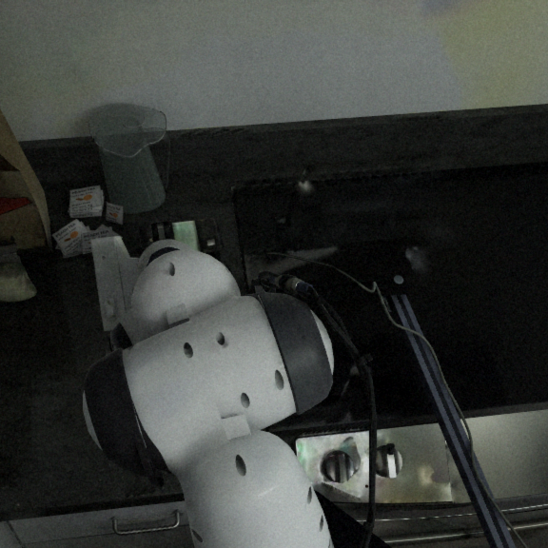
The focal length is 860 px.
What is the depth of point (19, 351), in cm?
142.3
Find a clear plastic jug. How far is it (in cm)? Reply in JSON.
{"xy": [146, 183], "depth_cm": 152.6}
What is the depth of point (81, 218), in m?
1.59
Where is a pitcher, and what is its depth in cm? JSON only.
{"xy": [123, 124], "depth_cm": 148.0}
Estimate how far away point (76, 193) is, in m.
1.58
